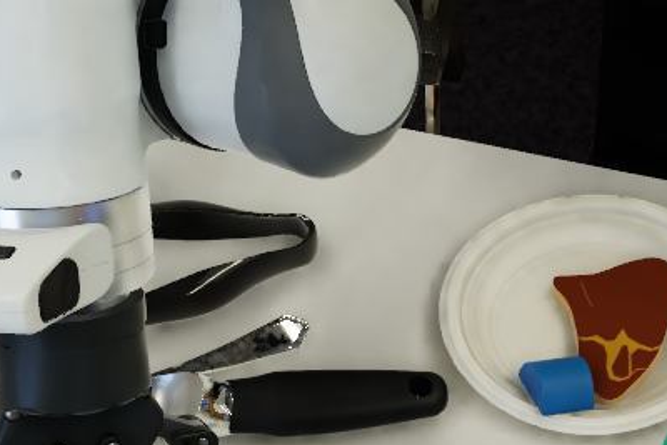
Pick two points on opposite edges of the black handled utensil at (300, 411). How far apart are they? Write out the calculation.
Physical size: about 3.5 cm
Endpoints: (300, 370), (300, 436)
Apparent size = 436 - 370 = 66 px
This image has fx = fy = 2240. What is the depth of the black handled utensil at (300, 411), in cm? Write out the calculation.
Distance = focal length * physical size / apparent size = 2240 * 3.5 / 66 = 118.8 cm
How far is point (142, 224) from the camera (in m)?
1.026
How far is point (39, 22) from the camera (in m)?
0.965
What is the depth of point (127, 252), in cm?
101.8
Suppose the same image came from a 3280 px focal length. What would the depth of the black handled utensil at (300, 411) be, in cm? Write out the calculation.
Distance = focal length * physical size / apparent size = 3280 * 3.5 / 66 = 173.9 cm
